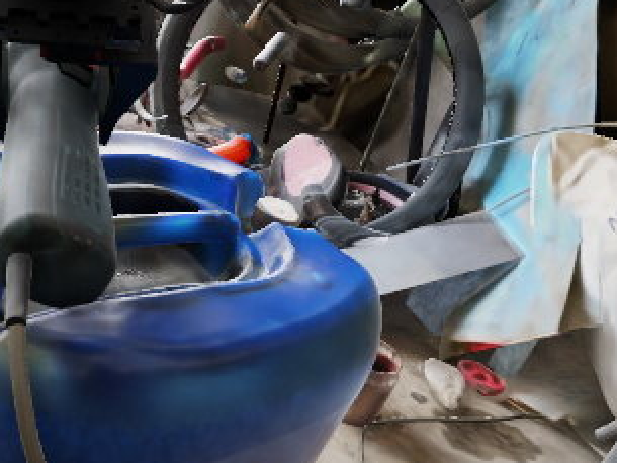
closer one? the stone at pixel (446, 387) / point (529, 69)
=> The stone at pixel (446, 387)
depth from camera for the grinder cord at pixel (17, 364)
[feet] No need to be exact.
=> 1 foot
Is the long grey strip at pixel (425, 247) set back farther from the camera than point (326, 265)? Return a boolean.
=> True
Depth-wise, which is further back, point (100, 102) or point (601, 174)?
=> Point (601, 174)
the depth at point (442, 461)? [feet] No need to be exact.
=> 4 feet
Would point (478, 257) be more than 10 feet from the camera in this shot? Return a boolean.
=> False
From where this photo was taken, how far away is point (512, 441)? [feet] No need to be exact.
=> 4 feet
how far between point (442, 461) and point (601, 174)
[feet] No need to be exact.
=> 2 feet
